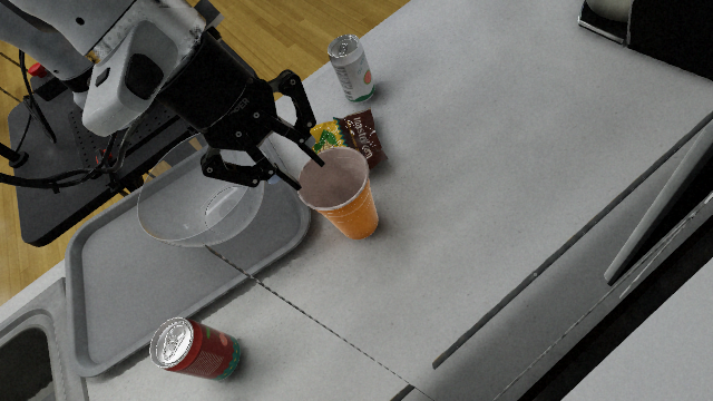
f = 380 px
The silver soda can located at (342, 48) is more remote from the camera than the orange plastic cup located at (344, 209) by 16.4 cm.
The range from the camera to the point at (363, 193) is 45.2 cm.
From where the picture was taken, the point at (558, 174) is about 50.7 cm away.
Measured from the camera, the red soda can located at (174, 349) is 42.1 cm away.
